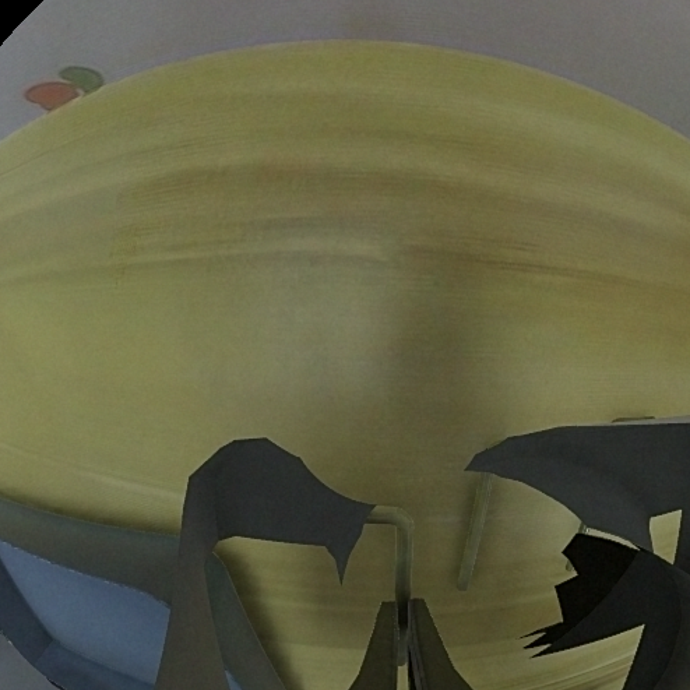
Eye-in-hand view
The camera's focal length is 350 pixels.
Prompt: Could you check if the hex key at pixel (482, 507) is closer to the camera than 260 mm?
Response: yes

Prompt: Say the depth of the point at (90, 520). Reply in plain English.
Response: Maybe 129 mm.

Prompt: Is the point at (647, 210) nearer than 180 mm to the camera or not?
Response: yes

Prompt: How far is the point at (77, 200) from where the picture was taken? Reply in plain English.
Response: Maybe 112 mm.

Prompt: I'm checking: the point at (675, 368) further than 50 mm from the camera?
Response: yes

